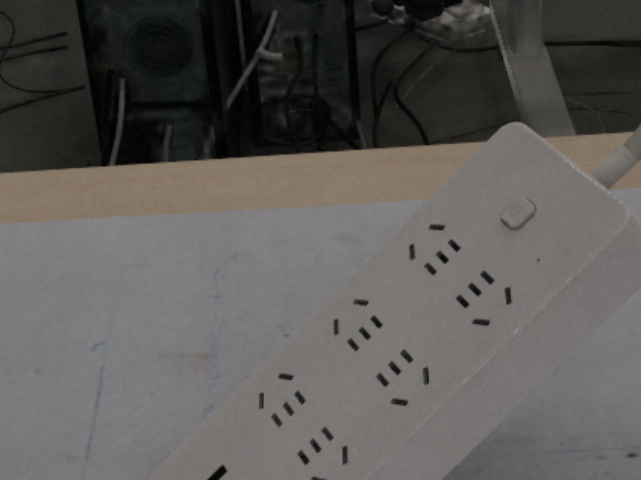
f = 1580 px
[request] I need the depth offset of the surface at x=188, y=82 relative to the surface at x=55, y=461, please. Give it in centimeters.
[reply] 128.8cm
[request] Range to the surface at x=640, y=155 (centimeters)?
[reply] 60.7cm
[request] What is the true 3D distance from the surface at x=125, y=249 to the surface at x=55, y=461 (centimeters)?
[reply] 17.0cm
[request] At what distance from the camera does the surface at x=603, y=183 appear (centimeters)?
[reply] 60.5cm
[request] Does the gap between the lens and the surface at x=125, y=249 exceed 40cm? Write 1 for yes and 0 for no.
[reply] 1
